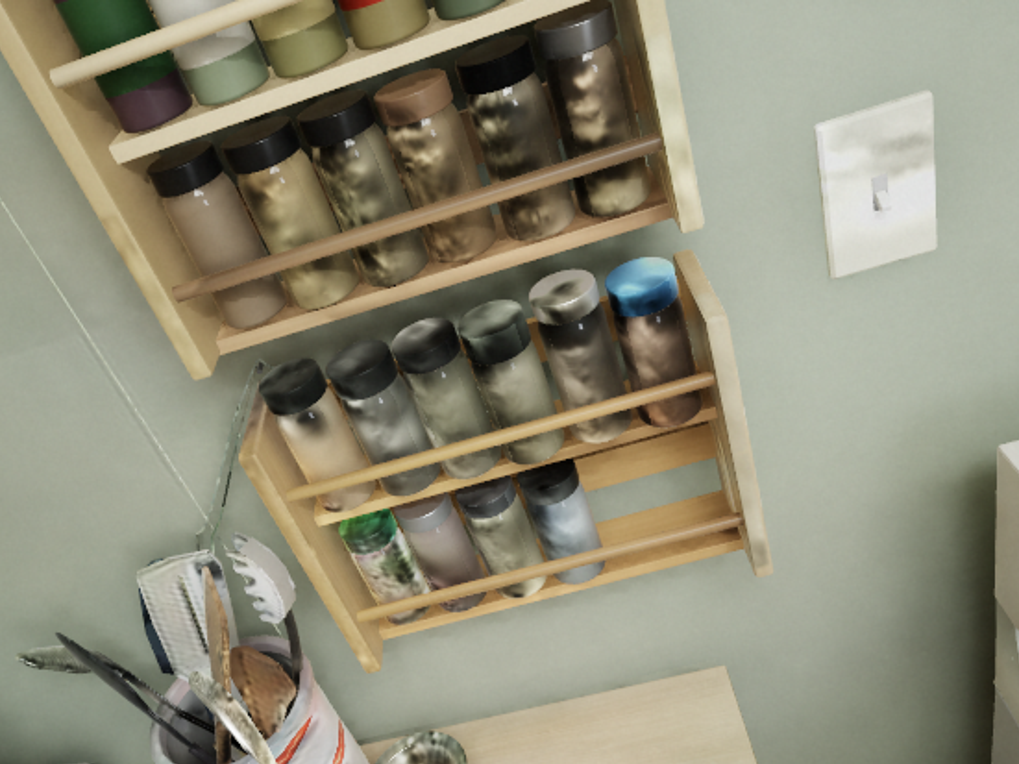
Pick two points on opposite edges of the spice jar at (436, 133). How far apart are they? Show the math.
Physical size ~ 4.4 cm
Edges: (392, 149), (464, 124)
Size in pixels = sqrt((464 - 392)**2 + (149 - 124)**2) = 76 px
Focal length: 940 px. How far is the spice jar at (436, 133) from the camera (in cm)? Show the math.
Depth = focal length * physical size / size in pixels = 940 * 4.4 / 76 = 54.4 cm
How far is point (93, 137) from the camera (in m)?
0.514
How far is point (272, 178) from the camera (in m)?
0.539
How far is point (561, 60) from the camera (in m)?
0.514
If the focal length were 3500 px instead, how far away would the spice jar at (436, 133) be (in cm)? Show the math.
Depth = focal length * physical size / size in pixels = 3500 * 4.4 / 76 = 202.6 cm
